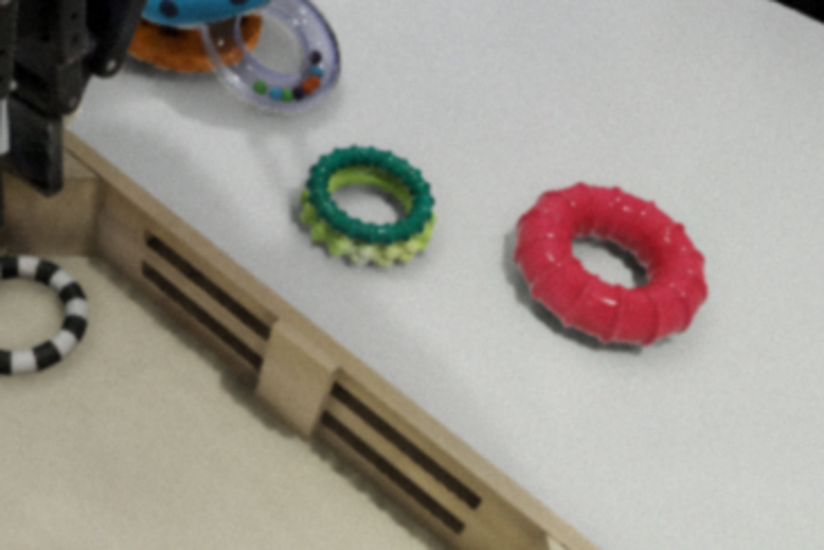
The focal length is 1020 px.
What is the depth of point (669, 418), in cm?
46.4
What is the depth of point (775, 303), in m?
0.524
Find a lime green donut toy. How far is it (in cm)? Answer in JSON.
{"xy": [392, 253], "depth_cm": 48.5}
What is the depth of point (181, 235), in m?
0.414
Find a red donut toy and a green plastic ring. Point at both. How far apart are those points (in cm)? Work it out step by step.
Red donut toy: at (633, 224), depth ≈ 51.2 cm
Green plastic ring: at (383, 158), depth ≈ 51.3 cm
Gap across the image ≈ 12.9 cm
Depth gap = 51.3 - 51.2 = 0.1 cm
Distance = √(gap across the image² + depth gap²) = √(12.9² + 0.1²) = 12.9 cm
